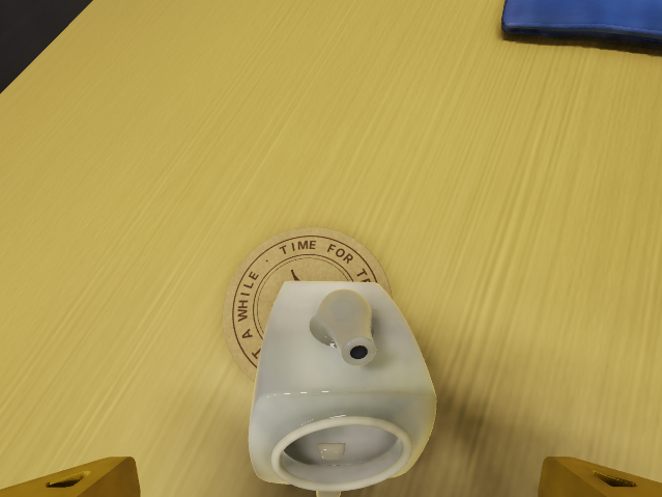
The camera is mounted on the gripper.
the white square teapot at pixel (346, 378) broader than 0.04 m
Yes.
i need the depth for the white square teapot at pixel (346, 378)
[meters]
0.118 m.
